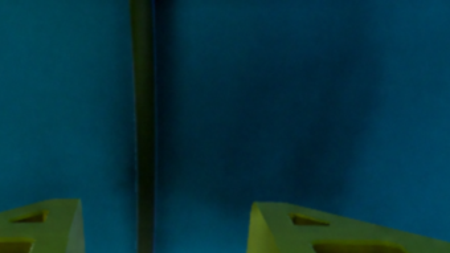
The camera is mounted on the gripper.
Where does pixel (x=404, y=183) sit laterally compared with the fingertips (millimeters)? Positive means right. 38
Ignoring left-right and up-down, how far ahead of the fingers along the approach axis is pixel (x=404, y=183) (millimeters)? 6
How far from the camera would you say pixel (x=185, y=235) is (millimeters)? 124
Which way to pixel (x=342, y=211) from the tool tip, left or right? right
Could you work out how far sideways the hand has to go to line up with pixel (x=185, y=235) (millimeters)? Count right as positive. 4
